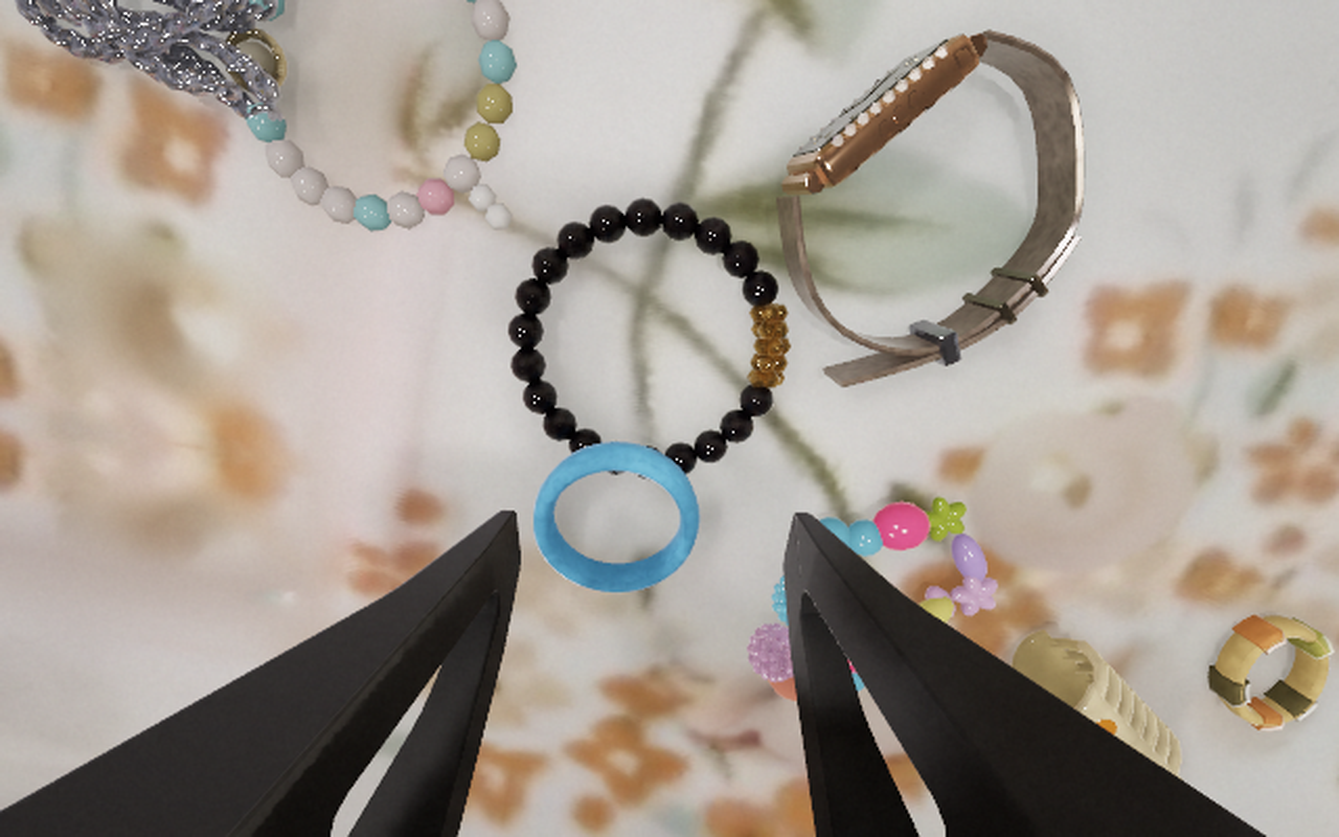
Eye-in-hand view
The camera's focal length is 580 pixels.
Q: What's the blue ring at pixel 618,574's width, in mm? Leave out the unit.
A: 38
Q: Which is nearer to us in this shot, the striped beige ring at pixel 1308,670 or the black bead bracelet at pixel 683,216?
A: black bead bracelet
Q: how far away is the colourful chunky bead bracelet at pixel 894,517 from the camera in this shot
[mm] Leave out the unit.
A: 138
